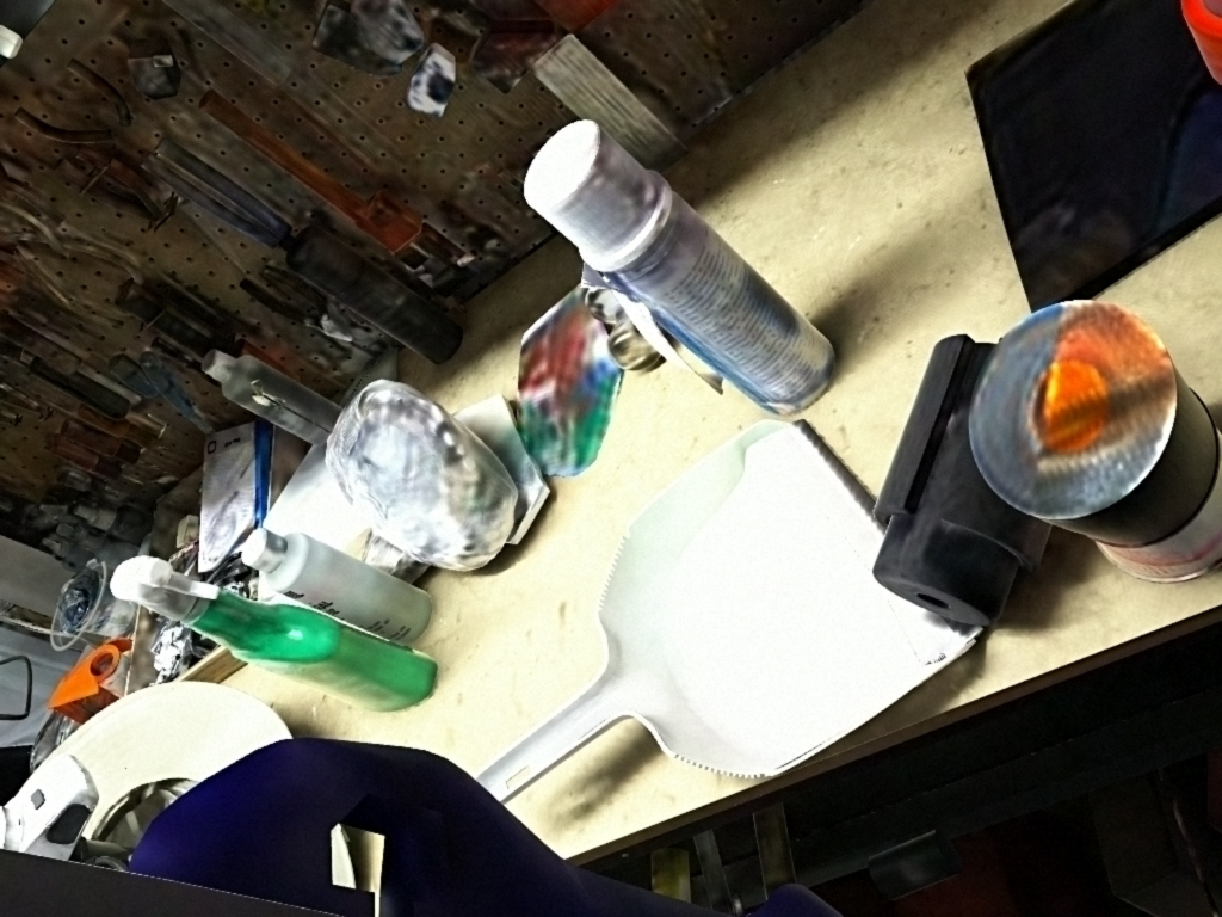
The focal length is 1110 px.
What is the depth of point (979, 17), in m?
0.862
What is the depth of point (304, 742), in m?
0.253
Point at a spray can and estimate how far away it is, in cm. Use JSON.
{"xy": [695, 302], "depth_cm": 71.1}
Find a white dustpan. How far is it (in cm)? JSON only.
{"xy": [684, 620], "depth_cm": 78.8}
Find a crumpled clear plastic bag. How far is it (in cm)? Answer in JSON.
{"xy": [426, 457], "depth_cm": 87.7}
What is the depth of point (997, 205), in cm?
76.8
